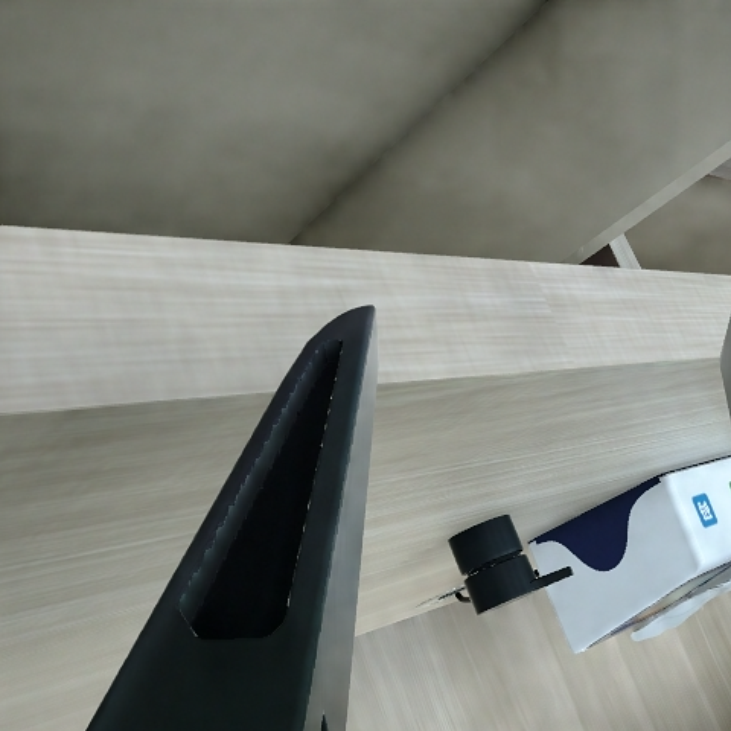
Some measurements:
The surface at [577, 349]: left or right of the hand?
Right
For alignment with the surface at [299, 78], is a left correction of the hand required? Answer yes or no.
Yes
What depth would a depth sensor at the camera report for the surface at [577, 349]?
241mm
